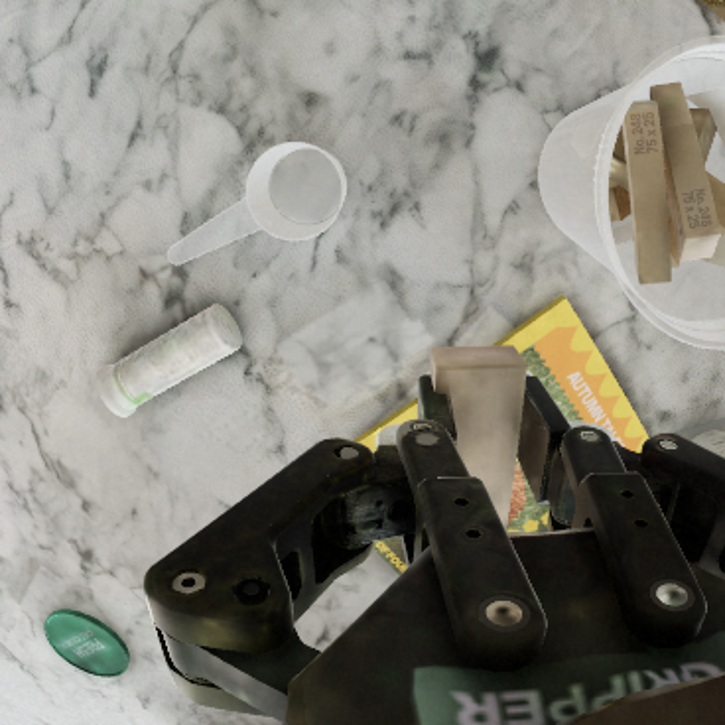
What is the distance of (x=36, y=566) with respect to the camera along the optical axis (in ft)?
1.353

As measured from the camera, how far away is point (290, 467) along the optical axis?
11.3 cm

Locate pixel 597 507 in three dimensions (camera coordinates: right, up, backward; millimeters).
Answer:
(41, -26, -94)

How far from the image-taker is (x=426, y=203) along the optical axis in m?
0.305

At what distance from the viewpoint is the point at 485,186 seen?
30.0 cm

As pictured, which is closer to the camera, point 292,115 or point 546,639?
point 546,639

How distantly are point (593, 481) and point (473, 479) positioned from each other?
0.023 m

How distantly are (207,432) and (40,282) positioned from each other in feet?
0.479

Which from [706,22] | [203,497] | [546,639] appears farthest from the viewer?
[203,497]

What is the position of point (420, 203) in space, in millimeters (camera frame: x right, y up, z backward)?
(32, 87, -305)

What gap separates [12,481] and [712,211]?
47.3cm

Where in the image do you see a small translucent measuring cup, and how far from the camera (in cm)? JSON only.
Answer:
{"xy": [286, 207], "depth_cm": 30.5}

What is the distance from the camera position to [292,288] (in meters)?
0.324

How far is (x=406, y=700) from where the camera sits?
0.210ft

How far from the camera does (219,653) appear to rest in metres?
0.078

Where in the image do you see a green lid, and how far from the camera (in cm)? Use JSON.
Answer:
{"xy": [73, 635], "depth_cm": 43.3}

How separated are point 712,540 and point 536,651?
0.065m

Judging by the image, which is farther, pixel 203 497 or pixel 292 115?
pixel 203 497

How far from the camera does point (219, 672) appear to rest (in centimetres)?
7.9
